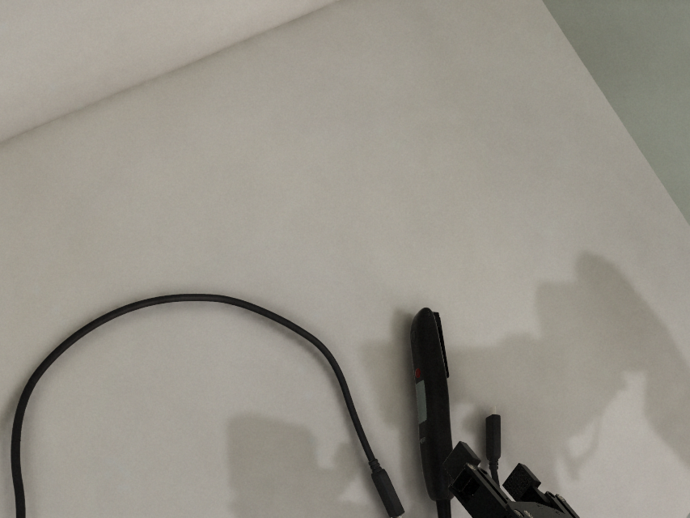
Depth of the surface at column 179, row 14 from the viewer in m? No need to be exact. Leave out the unit.
Answer:
0.55
Does the black data cable at column 390, row 495 or the surface at column 679, row 507 sit farther from the camera?
Answer:
surface at column 679, row 507
Work out how far the surface at column 417, row 19 is from the camera's viewpoint. In m, please. No need to be exact. Leave out the unit.
Answer:
0.83
Distance from camera to the surface at column 592, row 34 minus distance to the surface at column 600, row 149: what is it in m? No need to be exact. Leave out the unit.
Answer:
0.36
